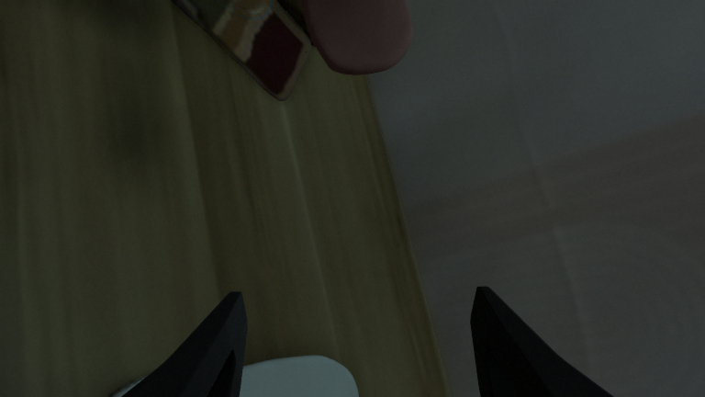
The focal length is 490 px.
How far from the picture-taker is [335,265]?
1.209 feet

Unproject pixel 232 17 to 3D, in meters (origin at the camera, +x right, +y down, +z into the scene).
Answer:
(-0.089, -0.135, 0.364)

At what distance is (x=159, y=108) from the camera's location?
29.7 centimetres

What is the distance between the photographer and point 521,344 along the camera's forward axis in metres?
0.099

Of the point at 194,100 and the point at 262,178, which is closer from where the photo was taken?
the point at 194,100

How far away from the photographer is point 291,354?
310 mm

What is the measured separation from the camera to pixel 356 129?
0.451 meters

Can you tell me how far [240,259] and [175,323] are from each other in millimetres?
58

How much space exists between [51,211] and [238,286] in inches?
4.28

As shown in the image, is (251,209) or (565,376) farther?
(251,209)

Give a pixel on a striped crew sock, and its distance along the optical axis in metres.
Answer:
[242, 32], 0.369 metres

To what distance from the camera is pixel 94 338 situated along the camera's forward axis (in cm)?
22.8

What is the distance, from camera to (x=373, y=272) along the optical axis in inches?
15.73

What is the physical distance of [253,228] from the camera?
1.053 ft

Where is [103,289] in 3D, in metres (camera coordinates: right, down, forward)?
(-0.122, 0.045, 0.238)

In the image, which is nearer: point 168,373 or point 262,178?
point 168,373

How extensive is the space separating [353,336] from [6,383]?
21.5cm

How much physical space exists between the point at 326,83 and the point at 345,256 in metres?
0.161
